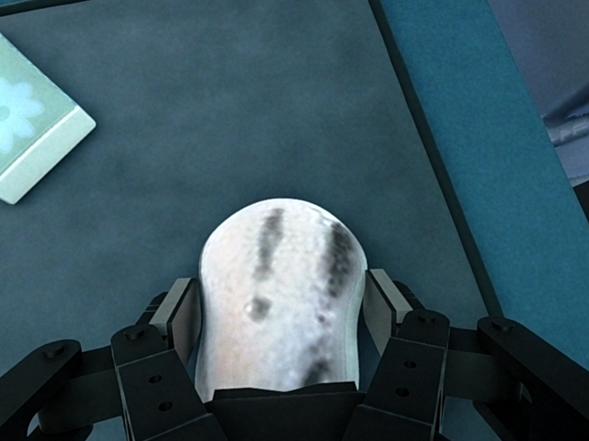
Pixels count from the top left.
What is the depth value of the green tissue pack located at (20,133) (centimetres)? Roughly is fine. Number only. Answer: 16
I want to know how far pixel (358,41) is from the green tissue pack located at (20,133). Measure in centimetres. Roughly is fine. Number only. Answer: 17
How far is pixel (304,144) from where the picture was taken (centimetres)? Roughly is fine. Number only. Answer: 19
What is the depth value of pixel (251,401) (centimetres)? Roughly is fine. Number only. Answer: 8
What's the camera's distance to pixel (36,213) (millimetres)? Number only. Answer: 176
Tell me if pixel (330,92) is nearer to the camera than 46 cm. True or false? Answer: True
